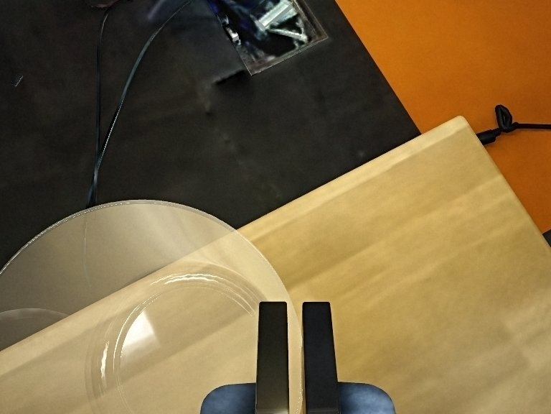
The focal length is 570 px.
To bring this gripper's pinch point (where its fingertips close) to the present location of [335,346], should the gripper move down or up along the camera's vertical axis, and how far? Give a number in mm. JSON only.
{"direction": "down", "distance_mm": 26}

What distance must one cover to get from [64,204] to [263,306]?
96.0 centimetres

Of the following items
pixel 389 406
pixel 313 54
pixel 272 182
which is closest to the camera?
pixel 389 406

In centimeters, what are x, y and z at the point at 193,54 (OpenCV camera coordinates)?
(-15.9, -29.5, 110.6)

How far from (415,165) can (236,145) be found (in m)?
0.809

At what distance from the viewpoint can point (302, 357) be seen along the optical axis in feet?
0.469

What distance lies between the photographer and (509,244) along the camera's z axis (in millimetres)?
257

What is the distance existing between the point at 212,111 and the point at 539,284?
882 mm

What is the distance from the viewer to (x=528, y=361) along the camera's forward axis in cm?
24.4

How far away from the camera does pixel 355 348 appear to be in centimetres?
24.5

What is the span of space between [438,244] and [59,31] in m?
1.058

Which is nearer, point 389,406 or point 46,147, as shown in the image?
point 389,406

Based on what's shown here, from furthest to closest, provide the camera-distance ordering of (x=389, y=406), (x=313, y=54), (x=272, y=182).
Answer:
(x=313, y=54)
(x=272, y=182)
(x=389, y=406)

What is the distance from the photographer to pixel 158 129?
3.497 ft

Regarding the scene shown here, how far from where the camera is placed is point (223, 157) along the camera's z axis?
1.051m

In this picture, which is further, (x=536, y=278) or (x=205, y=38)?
(x=205, y=38)

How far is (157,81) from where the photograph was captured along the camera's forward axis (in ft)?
3.580

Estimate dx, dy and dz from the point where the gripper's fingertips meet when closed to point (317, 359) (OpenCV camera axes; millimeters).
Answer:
(5, 1, -24)

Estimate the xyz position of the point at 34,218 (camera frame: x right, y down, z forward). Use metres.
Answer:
(-0.430, 0.021, 1.021)

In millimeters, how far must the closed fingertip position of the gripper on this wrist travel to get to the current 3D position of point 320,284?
99

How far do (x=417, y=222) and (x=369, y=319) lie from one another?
0.049 meters

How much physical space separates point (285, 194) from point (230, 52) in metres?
0.304

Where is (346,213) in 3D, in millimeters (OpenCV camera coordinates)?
(32, 3, 261)

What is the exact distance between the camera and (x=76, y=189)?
1.036 metres

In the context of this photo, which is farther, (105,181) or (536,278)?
(105,181)

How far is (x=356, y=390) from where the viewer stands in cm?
12.5

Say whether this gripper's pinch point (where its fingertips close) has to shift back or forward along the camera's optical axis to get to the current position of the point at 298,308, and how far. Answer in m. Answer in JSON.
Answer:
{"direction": "forward", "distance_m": 0.095}
